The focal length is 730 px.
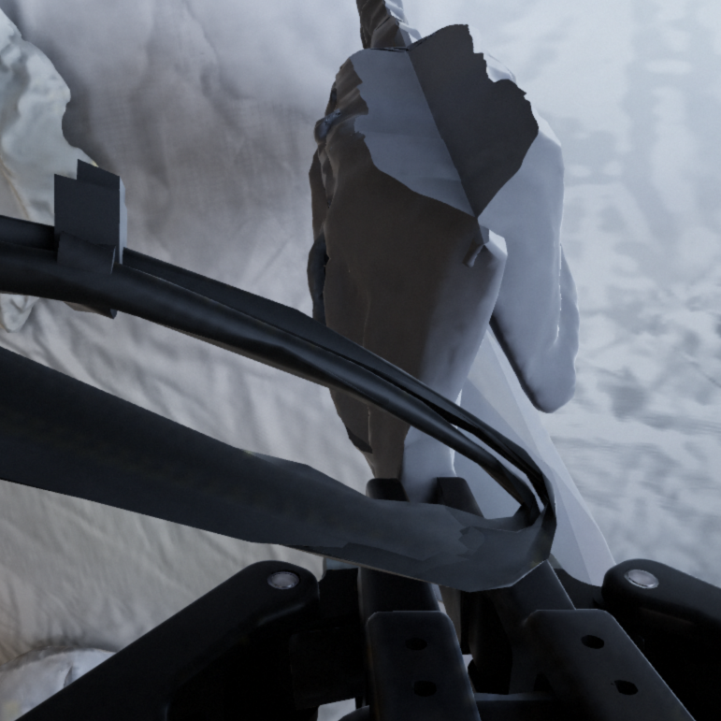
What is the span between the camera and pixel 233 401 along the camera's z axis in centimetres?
88.3

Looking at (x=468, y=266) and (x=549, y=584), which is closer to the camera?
(x=549, y=584)

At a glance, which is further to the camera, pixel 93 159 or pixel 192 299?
pixel 93 159

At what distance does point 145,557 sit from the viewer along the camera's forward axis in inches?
41.96

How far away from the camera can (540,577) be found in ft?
0.402

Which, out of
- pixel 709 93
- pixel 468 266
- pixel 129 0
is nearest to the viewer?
pixel 468 266

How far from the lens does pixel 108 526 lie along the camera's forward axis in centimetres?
104.7

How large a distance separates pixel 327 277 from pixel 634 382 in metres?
0.613

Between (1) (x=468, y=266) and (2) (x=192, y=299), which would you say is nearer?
(2) (x=192, y=299)

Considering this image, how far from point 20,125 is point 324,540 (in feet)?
2.403

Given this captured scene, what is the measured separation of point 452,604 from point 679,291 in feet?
2.076

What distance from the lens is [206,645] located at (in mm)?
100

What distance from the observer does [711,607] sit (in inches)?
4.53

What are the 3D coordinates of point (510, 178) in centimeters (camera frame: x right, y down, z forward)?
(3.6, -4.4, 18.1)

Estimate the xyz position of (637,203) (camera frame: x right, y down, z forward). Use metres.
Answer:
(0.244, -0.138, 0.671)

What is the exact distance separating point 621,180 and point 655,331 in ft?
0.515

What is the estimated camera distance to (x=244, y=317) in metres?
0.092

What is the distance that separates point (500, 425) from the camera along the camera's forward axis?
0.279 meters

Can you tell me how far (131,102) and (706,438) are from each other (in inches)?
26.43

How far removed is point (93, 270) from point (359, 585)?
6.7 centimetres

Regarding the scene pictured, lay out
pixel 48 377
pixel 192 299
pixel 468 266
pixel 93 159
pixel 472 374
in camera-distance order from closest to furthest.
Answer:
1. pixel 48 377
2. pixel 192 299
3. pixel 468 266
4. pixel 472 374
5. pixel 93 159

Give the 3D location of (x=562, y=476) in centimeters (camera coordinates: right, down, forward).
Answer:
(8.7, 5.1, 32.2)

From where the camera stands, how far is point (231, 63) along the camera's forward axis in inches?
26.55
